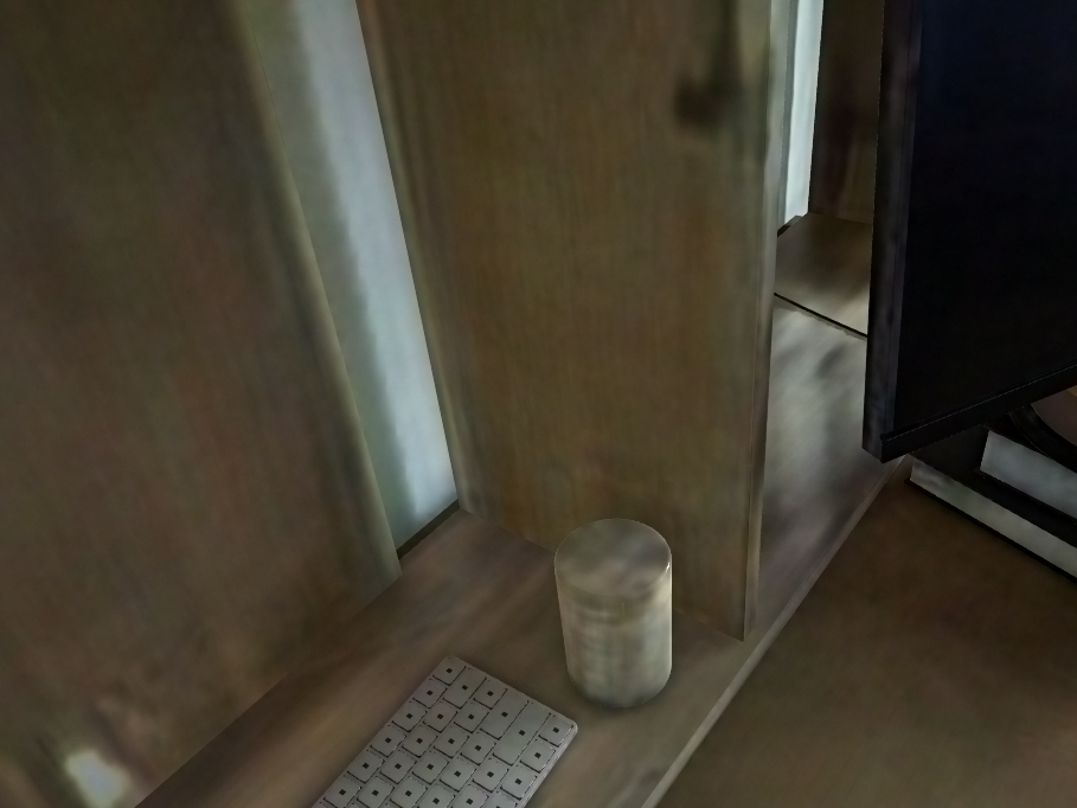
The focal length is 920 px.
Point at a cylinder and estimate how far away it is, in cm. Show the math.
Location: (596, 603)
Endpoints: (613, 518), (613, 707)
Size in pixels = 707 − 518 = 189 px
Actual size ≈ 11.1 cm
Distance from the camera = focal length × actual size ÷ size in pixels = 920 × 11.1 ÷ 189 = 54.0 cm
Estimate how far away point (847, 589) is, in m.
0.627
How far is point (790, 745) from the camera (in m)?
0.536
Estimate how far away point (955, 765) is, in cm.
51.6
